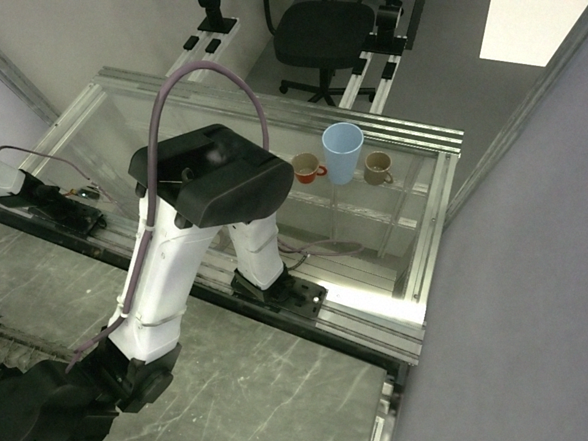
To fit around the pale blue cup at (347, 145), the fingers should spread 82 mm.
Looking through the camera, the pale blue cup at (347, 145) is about 714 mm away.
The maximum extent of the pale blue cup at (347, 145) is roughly 139 mm.
